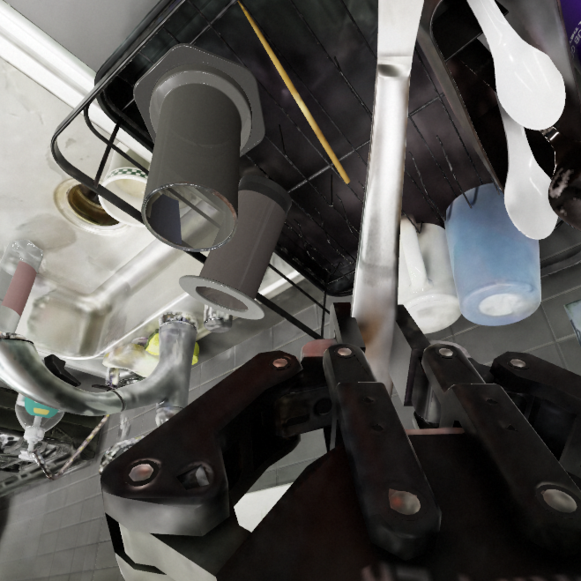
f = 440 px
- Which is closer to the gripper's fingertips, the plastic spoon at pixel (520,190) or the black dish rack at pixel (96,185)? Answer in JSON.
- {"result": "plastic spoon"}
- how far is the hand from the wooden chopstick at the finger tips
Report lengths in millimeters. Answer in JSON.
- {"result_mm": 277}
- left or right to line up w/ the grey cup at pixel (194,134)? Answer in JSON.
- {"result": "left"}
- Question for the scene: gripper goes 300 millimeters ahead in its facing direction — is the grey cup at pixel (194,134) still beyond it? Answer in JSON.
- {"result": false}
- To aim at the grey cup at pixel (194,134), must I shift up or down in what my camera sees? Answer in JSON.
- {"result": "up"}
